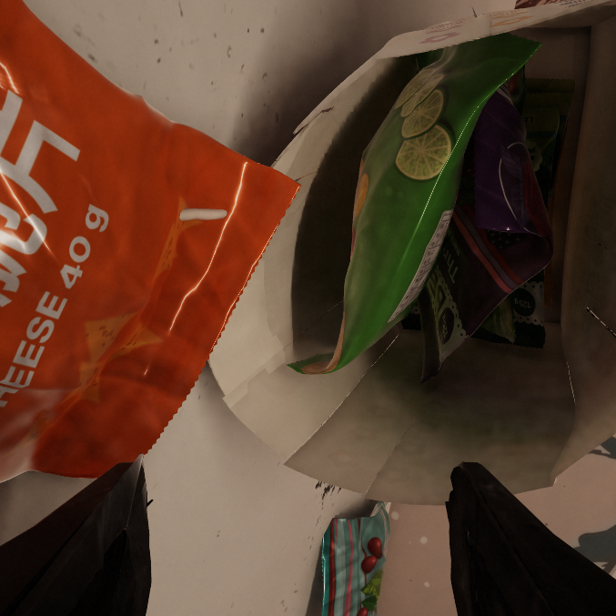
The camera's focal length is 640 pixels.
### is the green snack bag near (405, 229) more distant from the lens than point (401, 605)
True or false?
false

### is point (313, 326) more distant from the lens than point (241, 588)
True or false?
false

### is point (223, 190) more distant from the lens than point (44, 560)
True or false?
true

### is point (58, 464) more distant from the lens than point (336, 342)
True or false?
false

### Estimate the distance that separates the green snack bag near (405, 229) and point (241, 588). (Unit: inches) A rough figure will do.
11

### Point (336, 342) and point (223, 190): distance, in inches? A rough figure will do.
7

